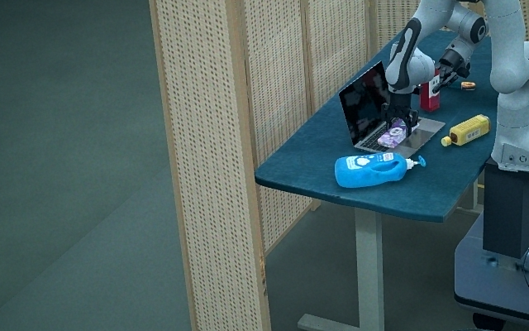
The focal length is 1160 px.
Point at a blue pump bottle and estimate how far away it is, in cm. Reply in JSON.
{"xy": [365, 176], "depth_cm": 383.2}
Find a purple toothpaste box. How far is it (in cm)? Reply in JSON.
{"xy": [396, 134], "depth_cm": 408.3}
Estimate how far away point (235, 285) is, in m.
4.034
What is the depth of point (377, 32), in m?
5.205
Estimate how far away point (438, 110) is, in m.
4.303
